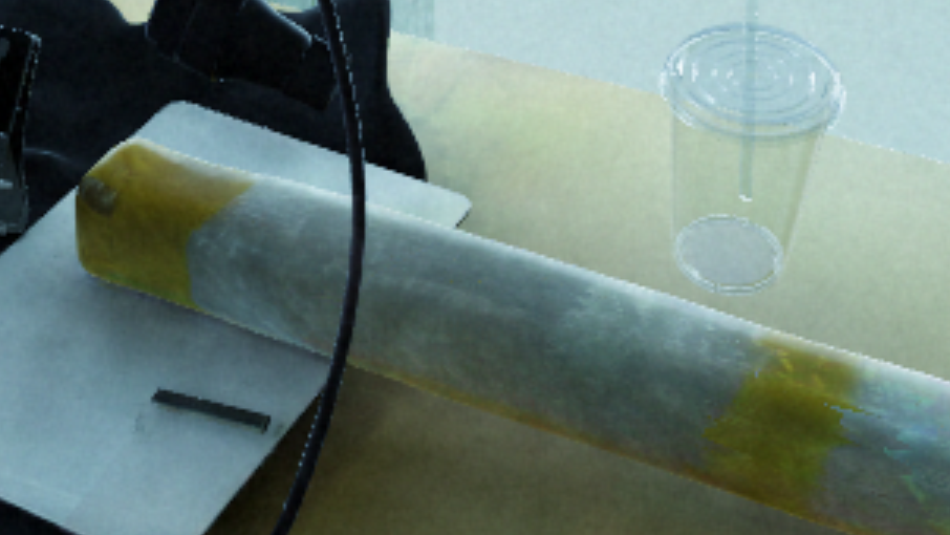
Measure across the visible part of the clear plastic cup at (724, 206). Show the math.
Real size ≈ 6.6 cm
Edges: (670, 199), (801, 218)
Size in the image = √((801 - 670)² + (218 - 199)²) = 132 px
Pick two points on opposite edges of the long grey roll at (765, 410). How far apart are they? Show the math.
Real size ≈ 7.6 cm
Edges: (737, 497), (791, 334)
Size in the image = √((791 - 737)² + (497 - 334)²) = 172 px
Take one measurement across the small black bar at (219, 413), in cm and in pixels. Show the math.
Real size ≈ 5.8 cm
Edges: (152, 396), (267, 425)
Size in the image = √((267 - 152)² + (425 - 396)²) = 119 px
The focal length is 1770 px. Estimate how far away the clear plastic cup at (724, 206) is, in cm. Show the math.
Distance = focal length · real size / size in the image = 1770 · 6.6 / 132 = 88.5 cm
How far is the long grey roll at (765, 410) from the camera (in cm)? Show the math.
Distance = focal length · real size / size in the image = 1770 · 7.6 / 172 = 78.2 cm
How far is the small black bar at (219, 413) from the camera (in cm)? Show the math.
Distance = focal length · real size / size in the image = 1770 · 5.8 / 119 = 86.3 cm
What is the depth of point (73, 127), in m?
1.03
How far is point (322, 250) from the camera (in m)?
0.84
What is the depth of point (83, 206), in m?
0.88
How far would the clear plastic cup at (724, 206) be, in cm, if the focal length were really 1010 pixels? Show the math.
Distance = focal length · real size / size in the image = 1010 · 6.6 / 132 = 50.5 cm
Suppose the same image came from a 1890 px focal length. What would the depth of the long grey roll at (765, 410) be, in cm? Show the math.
Distance = focal length · real size / size in the image = 1890 · 7.6 / 172 = 83.5 cm
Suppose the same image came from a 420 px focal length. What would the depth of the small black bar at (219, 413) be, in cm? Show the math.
Distance = focal length · real size / size in the image = 420 · 5.8 / 119 = 20.5 cm
